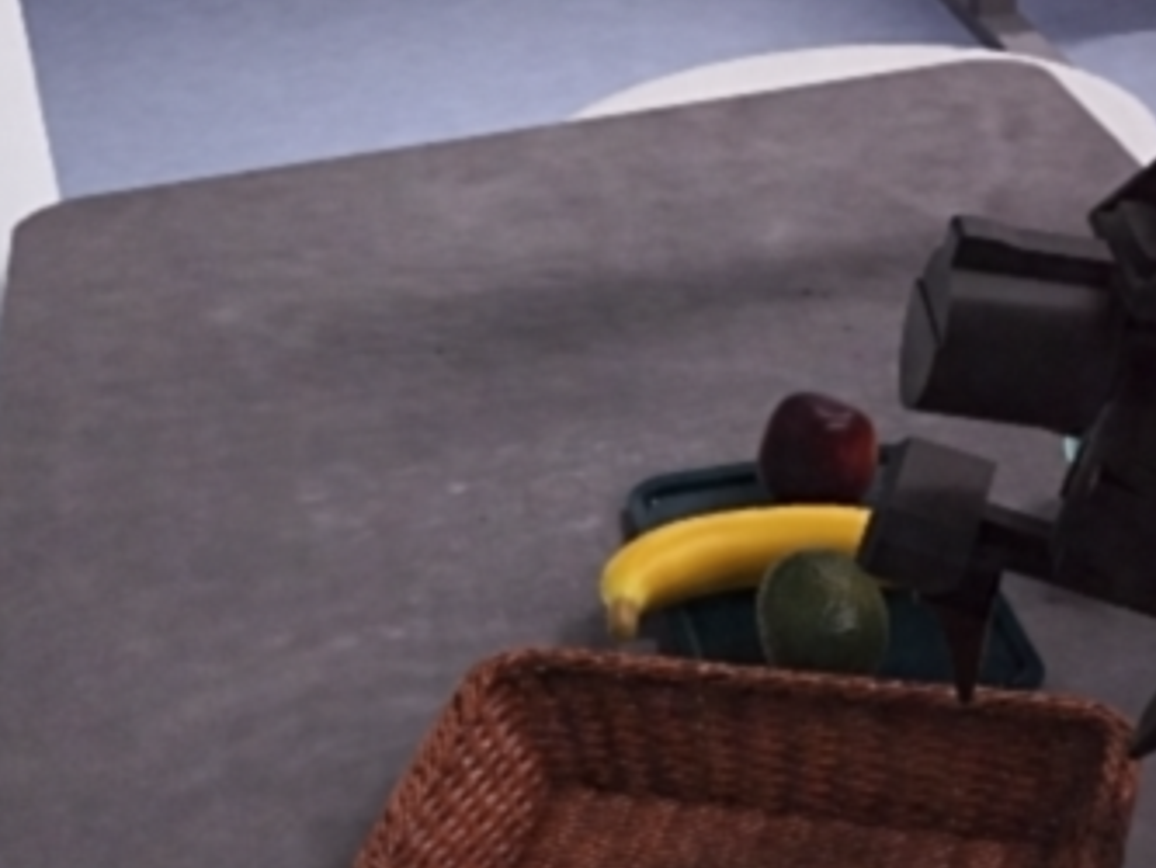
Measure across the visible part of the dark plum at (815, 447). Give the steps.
True size ≈ 6.3 cm
Opposite edges: (756, 447), (878, 447)
Apparent size = 878 - 756 = 122 px
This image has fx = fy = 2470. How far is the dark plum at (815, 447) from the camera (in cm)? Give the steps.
Depth = focal length · true size / apparent size = 2470 · 6.3 / 122 = 127.5 cm
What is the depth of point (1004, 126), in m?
1.777
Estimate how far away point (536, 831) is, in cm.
112.1
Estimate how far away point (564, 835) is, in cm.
111.7
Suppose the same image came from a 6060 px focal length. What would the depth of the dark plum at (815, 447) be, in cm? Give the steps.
Depth = focal length · true size / apparent size = 6060 · 6.3 / 122 = 312.9 cm
